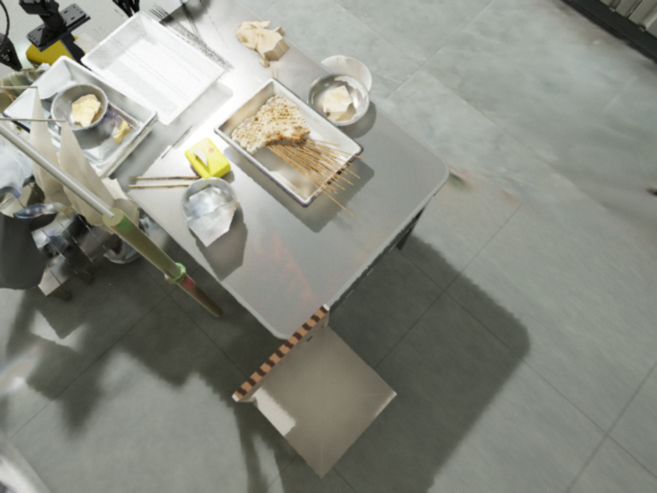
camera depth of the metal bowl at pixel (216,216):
4.4 feet
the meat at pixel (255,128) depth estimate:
4.7 feet
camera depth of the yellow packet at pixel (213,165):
4.6 feet
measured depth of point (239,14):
5.4 feet
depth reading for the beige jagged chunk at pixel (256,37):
5.2 feet
